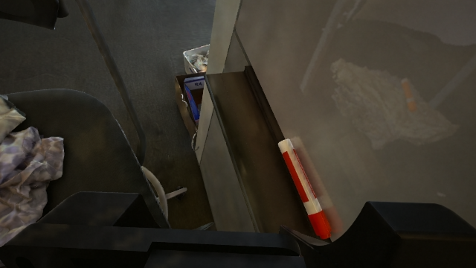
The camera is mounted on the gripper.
Operator: Per the end effector's camera, does it need to go up or down to point at the red marker at pixel [286, 149]?
Robot: Up.
Operator: Per the end effector's camera, does it need to go up or down to point at the surface at [248, 142]?
Robot: Up.
Operator: Per the end effector's camera, does it need to go up or down to point at the surface at [299, 106]?
Robot: Up.
